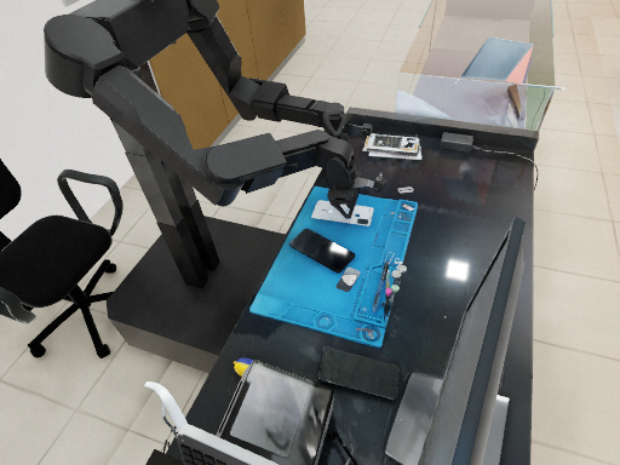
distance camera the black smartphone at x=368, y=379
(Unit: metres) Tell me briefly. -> 0.80 m.
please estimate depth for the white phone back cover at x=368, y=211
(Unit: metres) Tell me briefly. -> It's 1.13 m away.
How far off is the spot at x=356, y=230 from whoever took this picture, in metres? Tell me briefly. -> The depth is 1.09 m.
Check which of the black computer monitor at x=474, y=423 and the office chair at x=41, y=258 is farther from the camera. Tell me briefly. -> The office chair, by depth.
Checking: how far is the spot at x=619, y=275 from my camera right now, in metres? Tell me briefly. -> The depth is 1.84 m.
